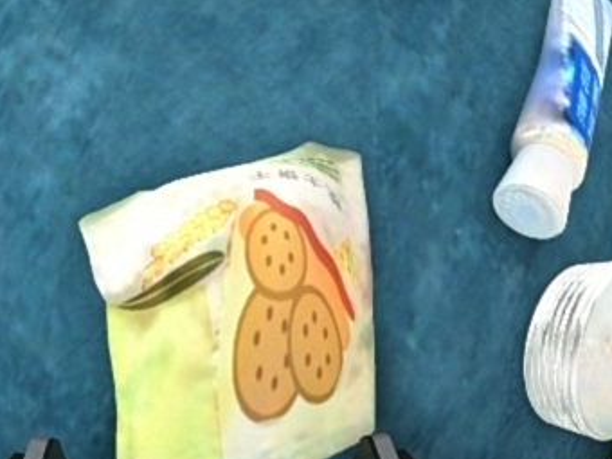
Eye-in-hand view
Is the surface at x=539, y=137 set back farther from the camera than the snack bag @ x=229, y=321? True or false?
true
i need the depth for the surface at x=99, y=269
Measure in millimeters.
122
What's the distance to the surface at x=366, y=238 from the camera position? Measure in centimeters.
15.0
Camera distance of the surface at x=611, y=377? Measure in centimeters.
13.0
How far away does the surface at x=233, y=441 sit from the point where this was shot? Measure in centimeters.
11.4
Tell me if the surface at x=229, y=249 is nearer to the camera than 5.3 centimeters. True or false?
false
